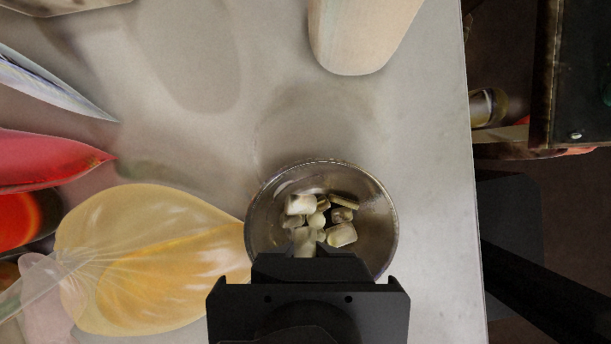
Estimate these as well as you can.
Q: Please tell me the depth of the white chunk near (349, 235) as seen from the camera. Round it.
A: about 21 centimetres
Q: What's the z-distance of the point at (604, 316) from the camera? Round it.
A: about 43 centimetres
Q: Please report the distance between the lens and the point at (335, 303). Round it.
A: about 10 centimetres
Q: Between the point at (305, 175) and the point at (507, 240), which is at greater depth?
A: the point at (507, 240)
